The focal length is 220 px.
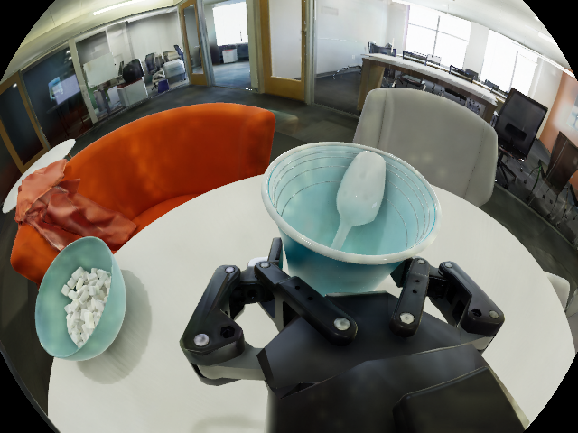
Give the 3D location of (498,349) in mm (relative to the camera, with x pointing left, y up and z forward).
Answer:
(-283, -180, 159)

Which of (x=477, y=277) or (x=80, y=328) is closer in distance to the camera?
(x=80, y=328)

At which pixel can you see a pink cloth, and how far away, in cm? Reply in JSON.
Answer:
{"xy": [84, 218], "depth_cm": 49.8}

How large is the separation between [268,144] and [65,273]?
0.604 meters

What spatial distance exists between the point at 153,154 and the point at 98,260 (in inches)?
24.13

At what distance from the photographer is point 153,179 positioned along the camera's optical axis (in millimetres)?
761

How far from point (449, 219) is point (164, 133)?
89.0 cm

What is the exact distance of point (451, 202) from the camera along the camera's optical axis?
348 mm

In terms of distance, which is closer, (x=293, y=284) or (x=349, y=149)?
(x=293, y=284)

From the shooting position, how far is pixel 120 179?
26.39 inches

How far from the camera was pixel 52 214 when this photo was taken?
14.90 inches

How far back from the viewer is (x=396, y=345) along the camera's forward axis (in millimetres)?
64

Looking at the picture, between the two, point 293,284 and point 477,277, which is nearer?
point 293,284

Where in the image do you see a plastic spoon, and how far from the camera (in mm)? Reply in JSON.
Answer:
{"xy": [369, 174], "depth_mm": 132}

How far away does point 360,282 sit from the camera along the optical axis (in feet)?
0.332

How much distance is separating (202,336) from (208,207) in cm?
30.3

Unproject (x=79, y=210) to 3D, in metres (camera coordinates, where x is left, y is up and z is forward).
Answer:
(0.670, 0.019, 0.478)

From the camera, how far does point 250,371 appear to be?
0.064 m

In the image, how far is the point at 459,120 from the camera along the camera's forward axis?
1.856ft

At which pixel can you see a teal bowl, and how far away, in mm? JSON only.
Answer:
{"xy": [95, 251], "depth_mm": 231}
